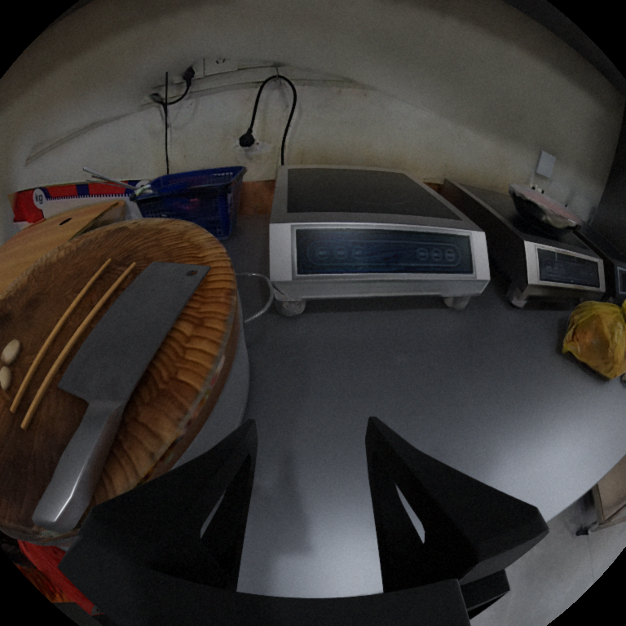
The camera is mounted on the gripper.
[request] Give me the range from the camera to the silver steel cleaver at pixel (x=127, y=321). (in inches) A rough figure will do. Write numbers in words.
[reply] Nine inches.
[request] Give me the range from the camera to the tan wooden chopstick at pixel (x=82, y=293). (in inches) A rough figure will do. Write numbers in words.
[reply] Ten inches.
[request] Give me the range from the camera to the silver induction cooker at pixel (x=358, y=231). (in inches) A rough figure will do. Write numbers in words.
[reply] Fourteen inches.
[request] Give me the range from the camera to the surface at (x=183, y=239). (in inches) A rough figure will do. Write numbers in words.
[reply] Thirteen inches.
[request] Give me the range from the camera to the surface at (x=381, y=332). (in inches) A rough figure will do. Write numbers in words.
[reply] Sixteen inches.
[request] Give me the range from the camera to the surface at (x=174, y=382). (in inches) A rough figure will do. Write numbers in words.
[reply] Seven inches.
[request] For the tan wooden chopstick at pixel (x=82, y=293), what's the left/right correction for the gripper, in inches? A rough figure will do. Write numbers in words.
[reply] Eleven inches to the left.
